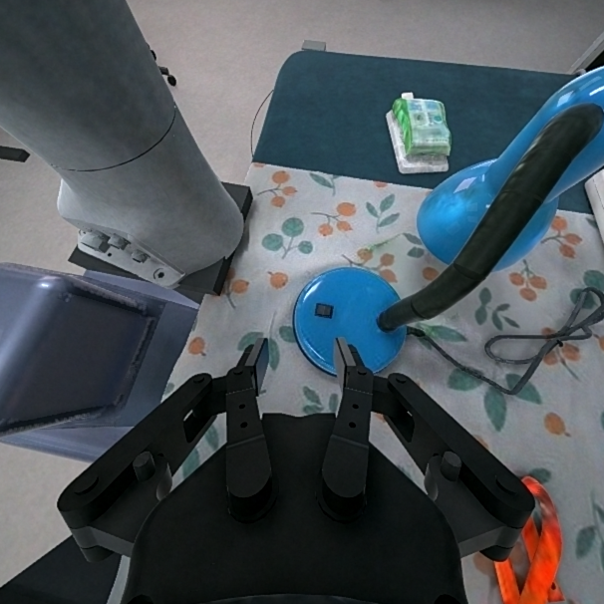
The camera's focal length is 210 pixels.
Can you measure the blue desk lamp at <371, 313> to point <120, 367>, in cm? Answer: About 44.2 centimeters.
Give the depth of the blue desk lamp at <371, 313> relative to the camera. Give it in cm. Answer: About 25.2 centimeters.
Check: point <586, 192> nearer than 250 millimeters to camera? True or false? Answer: False.
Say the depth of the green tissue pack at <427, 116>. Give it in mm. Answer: About 344 millimeters.
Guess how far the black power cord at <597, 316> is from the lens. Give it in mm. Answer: About 252 millimeters.
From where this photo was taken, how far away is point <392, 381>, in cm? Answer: About 10.4 centimeters.
